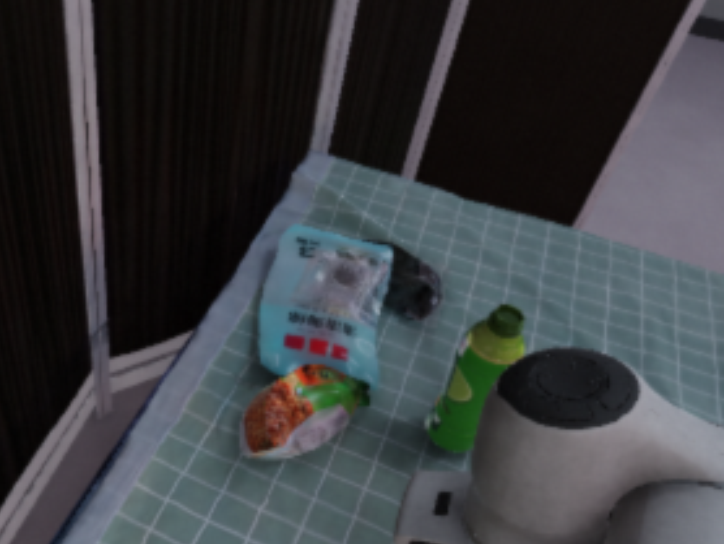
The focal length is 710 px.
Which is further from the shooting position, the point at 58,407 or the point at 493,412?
the point at 58,407

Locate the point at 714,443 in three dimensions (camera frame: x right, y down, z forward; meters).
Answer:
(0.182, 0.093, 0.429)

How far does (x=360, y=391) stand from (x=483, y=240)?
42.3cm

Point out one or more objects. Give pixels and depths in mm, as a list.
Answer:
- light blue package (298,311): 975 mm
- black package (410,277): 1072 mm

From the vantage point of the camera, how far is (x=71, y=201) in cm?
112.7

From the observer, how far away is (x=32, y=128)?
0.939m

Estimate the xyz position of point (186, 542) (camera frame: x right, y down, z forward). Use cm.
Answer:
(-18.7, 28.8, 72.3)

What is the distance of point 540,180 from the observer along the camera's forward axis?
2.012m

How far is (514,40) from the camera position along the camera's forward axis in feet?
5.745

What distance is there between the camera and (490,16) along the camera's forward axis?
1710 millimetres

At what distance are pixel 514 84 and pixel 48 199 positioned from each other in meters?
1.185

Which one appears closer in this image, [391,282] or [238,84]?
[391,282]

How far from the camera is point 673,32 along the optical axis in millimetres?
1767

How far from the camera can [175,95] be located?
1.163 m

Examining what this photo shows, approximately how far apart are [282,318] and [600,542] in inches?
22.20

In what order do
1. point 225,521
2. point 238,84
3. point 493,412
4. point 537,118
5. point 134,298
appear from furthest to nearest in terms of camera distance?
point 537,118, point 134,298, point 238,84, point 225,521, point 493,412

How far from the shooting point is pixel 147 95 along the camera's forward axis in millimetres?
1123

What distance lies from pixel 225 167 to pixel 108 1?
1.416ft
